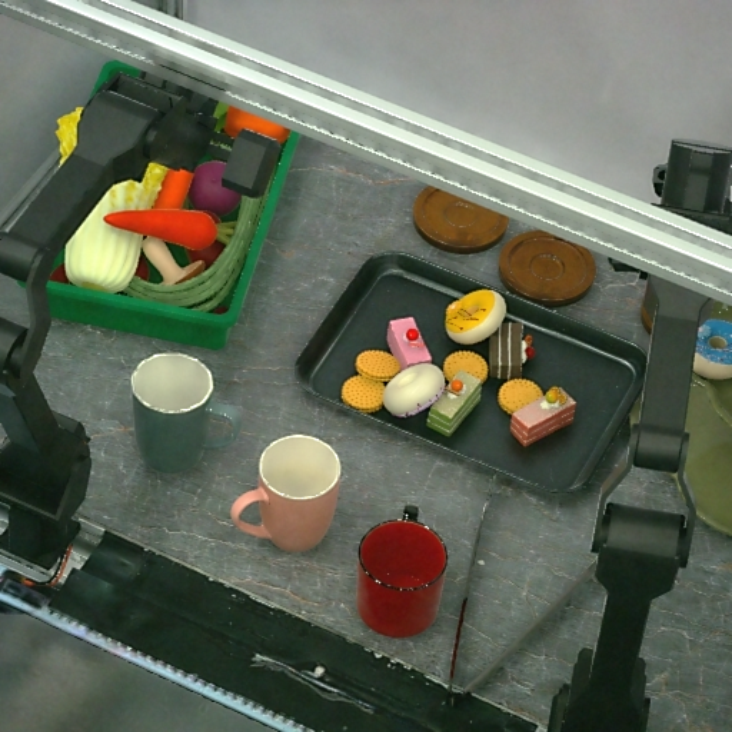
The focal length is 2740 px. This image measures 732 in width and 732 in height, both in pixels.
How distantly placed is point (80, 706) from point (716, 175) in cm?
80.0

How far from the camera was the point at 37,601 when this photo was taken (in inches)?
107.38

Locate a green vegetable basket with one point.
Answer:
(112, 309)

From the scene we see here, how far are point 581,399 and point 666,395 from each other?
61.7 cm

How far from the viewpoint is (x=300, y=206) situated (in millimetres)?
3127

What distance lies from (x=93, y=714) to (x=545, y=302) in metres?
0.731

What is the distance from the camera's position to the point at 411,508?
2.739 m

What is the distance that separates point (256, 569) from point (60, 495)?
21.4cm

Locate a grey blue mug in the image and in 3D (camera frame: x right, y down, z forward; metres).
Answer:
(172, 436), at (-0.197, 0.072, 2.790)

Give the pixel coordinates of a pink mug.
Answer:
(285, 486)

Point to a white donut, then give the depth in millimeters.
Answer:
(419, 395), 2876 millimeters

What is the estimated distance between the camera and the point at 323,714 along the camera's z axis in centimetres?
266.3

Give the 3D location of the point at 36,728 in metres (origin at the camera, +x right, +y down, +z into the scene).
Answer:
(-0.317, 0.348, 2.629)

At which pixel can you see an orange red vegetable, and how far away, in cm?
(182, 222), 296.8 cm

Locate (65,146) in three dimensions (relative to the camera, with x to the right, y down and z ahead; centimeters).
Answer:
(-32.7, -23.9, 297.8)

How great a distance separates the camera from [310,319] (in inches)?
118.57

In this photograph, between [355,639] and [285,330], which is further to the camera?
[285,330]

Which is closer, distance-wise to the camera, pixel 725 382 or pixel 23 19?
pixel 23 19

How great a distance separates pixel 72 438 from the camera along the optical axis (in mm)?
2672

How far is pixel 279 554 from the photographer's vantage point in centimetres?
279.3

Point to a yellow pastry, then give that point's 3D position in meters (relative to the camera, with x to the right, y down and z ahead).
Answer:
[468,326], at (0.111, -0.043, 2.962)

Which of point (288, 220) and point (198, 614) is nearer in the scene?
point (198, 614)

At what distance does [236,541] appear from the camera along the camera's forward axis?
2.801 metres
